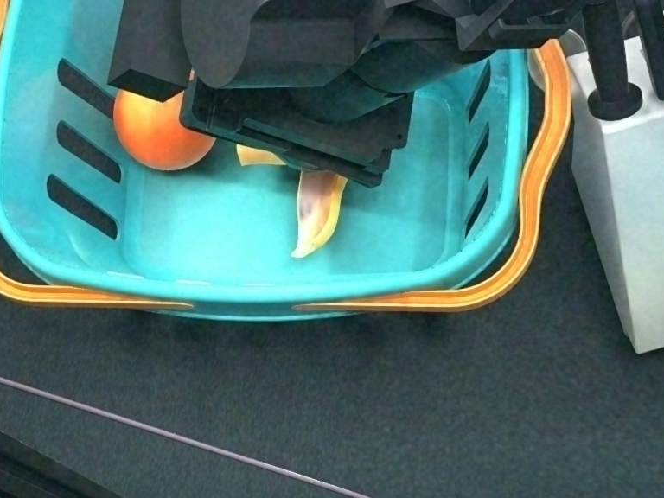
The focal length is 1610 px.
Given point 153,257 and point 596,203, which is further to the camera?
point 153,257

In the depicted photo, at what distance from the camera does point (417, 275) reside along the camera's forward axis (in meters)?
0.689

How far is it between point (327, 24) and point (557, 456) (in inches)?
11.53

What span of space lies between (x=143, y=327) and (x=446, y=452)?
17.0cm

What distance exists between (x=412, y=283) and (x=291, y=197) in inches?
6.54

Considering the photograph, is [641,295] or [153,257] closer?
[641,295]

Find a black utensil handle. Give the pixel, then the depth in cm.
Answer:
(605, 63), 67.5 cm

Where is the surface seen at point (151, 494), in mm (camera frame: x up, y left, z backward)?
(-123, 90, -808)

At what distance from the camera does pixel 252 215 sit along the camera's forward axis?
2.756 ft

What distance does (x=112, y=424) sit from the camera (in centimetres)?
82.1

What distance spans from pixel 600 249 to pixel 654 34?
0.159m

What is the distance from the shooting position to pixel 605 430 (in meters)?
0.787

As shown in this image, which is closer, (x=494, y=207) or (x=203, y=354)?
(x=494, y=207)

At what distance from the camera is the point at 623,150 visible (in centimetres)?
69.5

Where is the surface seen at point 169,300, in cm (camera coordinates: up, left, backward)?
(-2.3, 7.1, -70.8)

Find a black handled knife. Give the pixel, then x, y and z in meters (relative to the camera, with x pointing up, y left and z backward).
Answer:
[654, 19], at (0.094, -0.133, -0.660)

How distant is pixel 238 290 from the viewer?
2.288ft

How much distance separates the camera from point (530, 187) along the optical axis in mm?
706

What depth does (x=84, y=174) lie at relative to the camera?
2.648 feet
